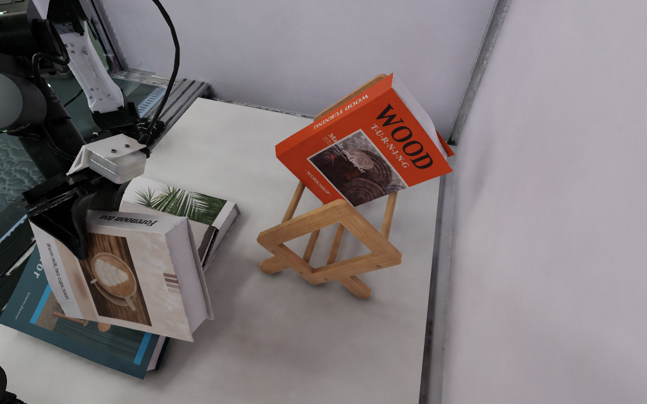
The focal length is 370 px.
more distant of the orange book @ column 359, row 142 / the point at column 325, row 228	point at column 325, row 228
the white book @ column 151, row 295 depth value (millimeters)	459
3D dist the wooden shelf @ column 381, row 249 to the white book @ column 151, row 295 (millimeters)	315
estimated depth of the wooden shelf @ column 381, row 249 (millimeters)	551
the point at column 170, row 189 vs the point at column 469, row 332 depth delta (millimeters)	277
